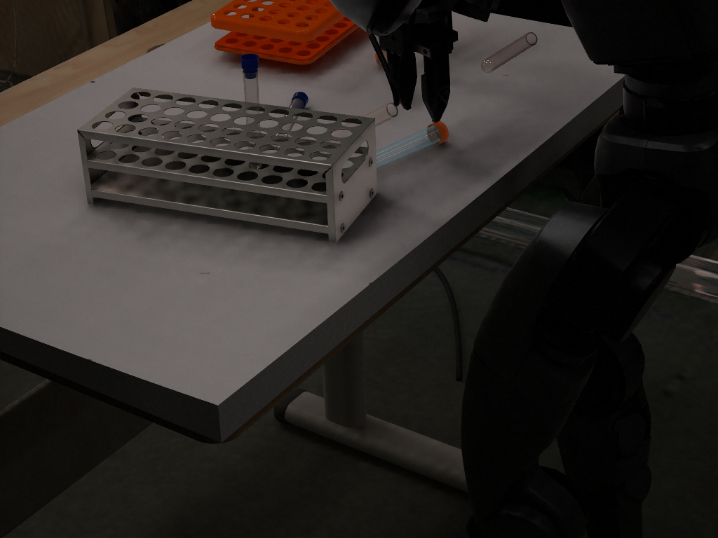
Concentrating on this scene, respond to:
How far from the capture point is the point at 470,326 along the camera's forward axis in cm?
237.0

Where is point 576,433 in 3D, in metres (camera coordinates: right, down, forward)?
(0.242, 0.184, 1.625)

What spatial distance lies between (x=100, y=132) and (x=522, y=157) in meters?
0.391

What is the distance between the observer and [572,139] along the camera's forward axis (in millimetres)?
1457

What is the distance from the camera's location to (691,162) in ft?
3.902

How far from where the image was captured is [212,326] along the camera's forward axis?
1132 mm

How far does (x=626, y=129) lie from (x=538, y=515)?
1.237 feet

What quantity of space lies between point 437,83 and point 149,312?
0.358 m

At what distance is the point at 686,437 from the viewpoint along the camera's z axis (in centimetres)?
208.6

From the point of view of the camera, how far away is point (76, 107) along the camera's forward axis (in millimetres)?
1508

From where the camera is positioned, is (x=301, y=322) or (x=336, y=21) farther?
(x=336, y=21)

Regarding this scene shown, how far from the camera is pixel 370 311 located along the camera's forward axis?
119.2cm

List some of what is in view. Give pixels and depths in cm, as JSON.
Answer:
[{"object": "open clear tube", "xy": [491, 61], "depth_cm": 154.9}, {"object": "blue capped clear tube", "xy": [250, 92], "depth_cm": 129.7}, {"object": "orange capped blue tube", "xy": [410, 144], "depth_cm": 137.7}, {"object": "silver metal tube rack", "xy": [193, 175], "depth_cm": 126.5}]

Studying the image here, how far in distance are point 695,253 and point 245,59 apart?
144.0 centimetres

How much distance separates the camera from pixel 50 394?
1575mm

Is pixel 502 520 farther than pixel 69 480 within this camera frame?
No

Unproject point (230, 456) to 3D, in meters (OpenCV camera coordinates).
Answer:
(-0.185, 0.270, 2.099)

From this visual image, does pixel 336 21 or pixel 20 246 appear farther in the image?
pixel 336 21
